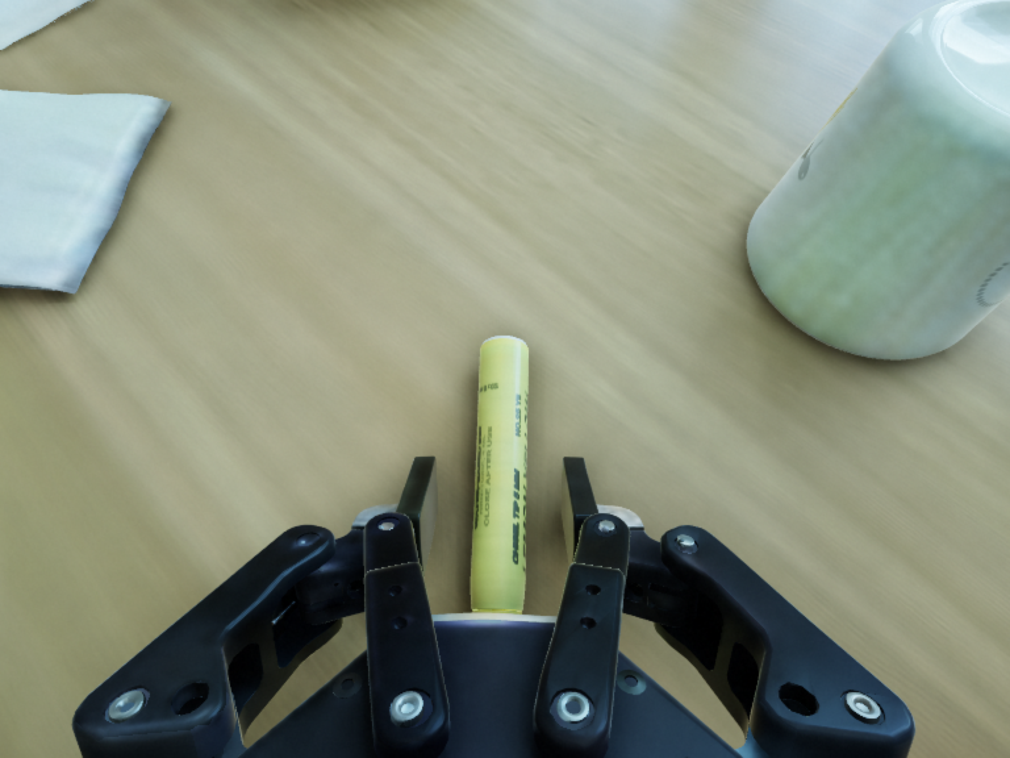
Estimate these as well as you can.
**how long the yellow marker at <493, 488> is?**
About 91 millimeters.

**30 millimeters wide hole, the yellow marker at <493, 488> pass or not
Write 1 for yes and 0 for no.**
1

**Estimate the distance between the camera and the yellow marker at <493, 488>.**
About 171 millimeters.

